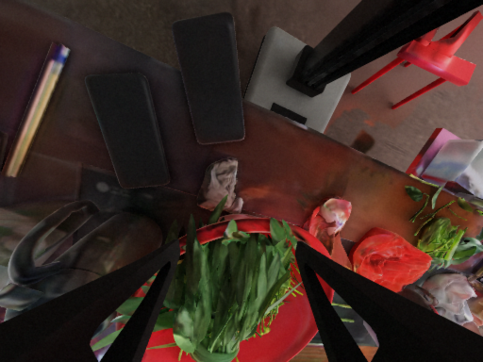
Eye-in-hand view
**Question:** Figure out the distance from the fingertips to the dark teapot at <123, 250>.
**Answer:** 7.8 in

**Question:** How much up or down, in tool terms, separates the jaws' aim from the black phone at <219, 86>?
**Answer:** up: 5.9 in

**Question:** Please report the left/right offset of the black phone at <219, 86> from the gripper.
**Answer:** left: 1.2 in

**Question:** The greens at <274, 242> are to the right of the end effector, true? Reply YES or NO.
**Answer:** YES

**Question:** find the forward offset of the greens at <274, 242> from the fingertips along the approach axis
**Answer:** 2.2 in

**Question:** wrist view, how much up or down to line the jaws with the surface at <52, 22>?
**Answer:** up: 8.6 in

**Question:** Which would be closer to the fingertips, the surface at <164, 214> or the surface at <241, 198>?
**Answer:** the surface at <241, 198>

